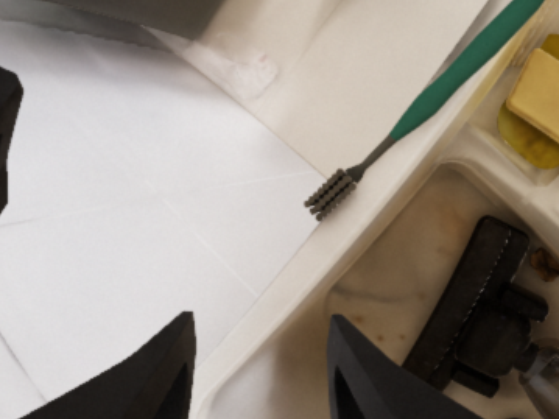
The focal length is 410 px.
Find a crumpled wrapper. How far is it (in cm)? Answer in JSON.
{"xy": [223, 64], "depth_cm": 118.8}
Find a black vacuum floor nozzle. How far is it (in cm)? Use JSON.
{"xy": [481, 293], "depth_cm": 40.7}
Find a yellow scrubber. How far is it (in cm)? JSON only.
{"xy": [519, 133], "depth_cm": 25.3}
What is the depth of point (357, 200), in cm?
21.1
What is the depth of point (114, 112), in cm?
68.1
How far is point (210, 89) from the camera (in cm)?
114.7
